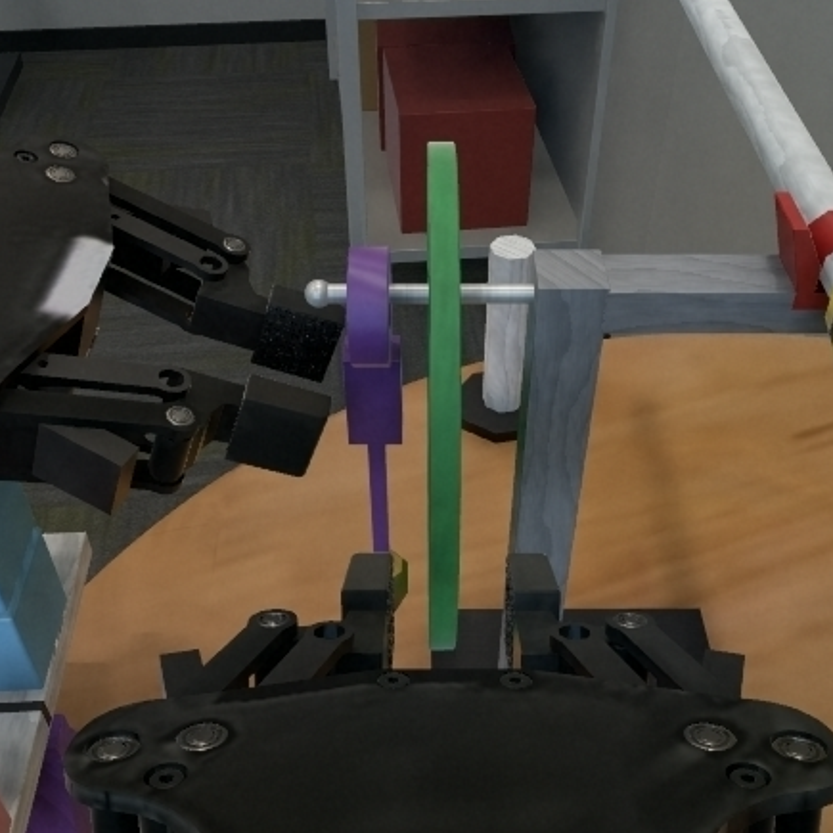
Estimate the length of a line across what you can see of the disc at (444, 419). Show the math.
Actual size ≈ 10.7 cm
Edge pixels: (444, 142), (444, 649)
Size in the image = 649 − 142 = 507 px
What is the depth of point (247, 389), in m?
0.198
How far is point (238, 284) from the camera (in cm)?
22.6
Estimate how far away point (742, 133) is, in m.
1.092
